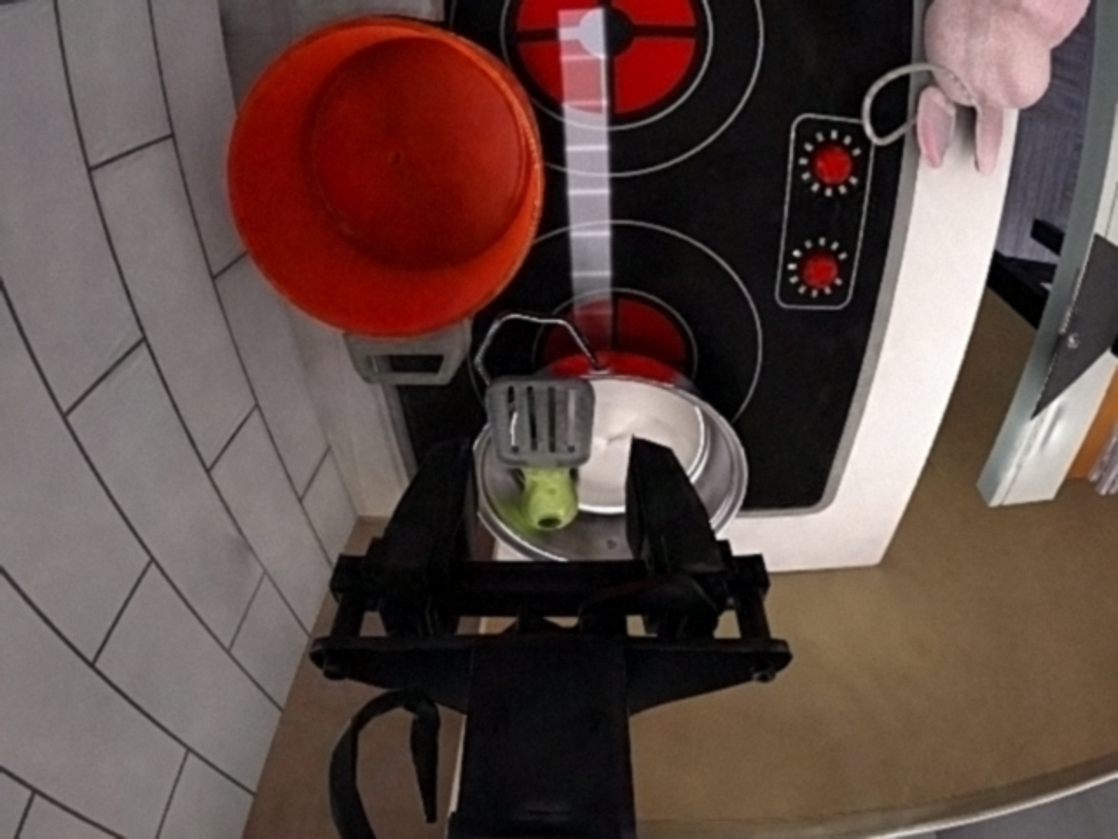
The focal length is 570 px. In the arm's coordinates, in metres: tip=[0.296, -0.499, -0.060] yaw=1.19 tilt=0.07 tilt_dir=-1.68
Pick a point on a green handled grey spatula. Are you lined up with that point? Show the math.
Green handled grey spatula: pixel (549, 483)
Spot straight below the gripper: (557, 415)
Gap right in the image ~ -0.003 m
Gap up in the image ~ -0.035 m
Image right, in the arm's axes = (cos(yaw), sin(yaw)) = (cos(1.19), sin(1.19)) = (0.372, 0.928)
Image up, in the arm's axes = (-sin(yaw), cos(yaw)) = (-0.928, 0.372)
Move = gap right * image right + gap up * image up = -0.003 * (0.372, 0.928) + (-0.035) * (-0.928, 0.372) = (0.031, -0.016) m
Goal = tip + move = (0.296, -0.499) + (0.031, -0.016) = (0.327, -0.515) m
Length of the move = sqrt(0.031**2 + (-0.016)**2) = 0.035 m
Lined up (within 0.02 m)? 0.035 >= 0.02, so no
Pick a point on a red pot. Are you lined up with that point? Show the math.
Red pot: pixel (357, 180)
Spot straight below the gripper: (557, 415)
Gap right in the image ~ -0.065 m
Gap up in the image ~ 0.069 m
Image right, in the arm's axes = (cos(yaw), sin(yaw)) = (cos(1.19), sin(1.19)) = (0.372, 0.928)
Image up, in the arm's axes = (-sin(yaw), cos(yaw)) = (-0.928, 0.372)
Move = gap right * image right + gap up * image up = -0.065 * (0.372, 0.928) + 0.069 * (-0.928, 0.372) = (-0.088, -0.035) m
Goal = tip + move = (0.296, -0.499) + (-0.088, -0.035) = (0.208, -0.534) m
Length of the move = sqrt((-0.088)**2 + (-0.035)**2) = 0.095 m
Lined up (within 0.02 m)? 0.095 >= 0.02, so no
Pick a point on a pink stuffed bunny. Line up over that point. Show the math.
Pink stuffed bunny: pixel (1001, 42)
Spot straight below the gripper: (557, 415)
Gap right in the image ~ 0.123 m
Gap up in the image ~ 0.129 m
Image right, in the arm's axes = (cos(yaw), sin(yaw)) = (cos(1.19), sin(1.19)) = (0.372, 0.928)
Image up, in the arm's axes = (-sin(yaw), cos(yaw)) = (-0.928, 0.372)
Move = gap right * image right + gap up * image up = 0.123 * (0.372, 0.928) + 0.129 * (-0.928, 0.372) = (-0.074, 0.162) m
Goal = tip + move = (0.296, -0.499) + (-0.074, 0.162) = (0.222, -0.337) m
Length of the move = sqrt((-0.074)**2 + 0.162**2) = 0.178 m
Already lined up (within 0.02 m)? 0.178 >= 0.02, so no
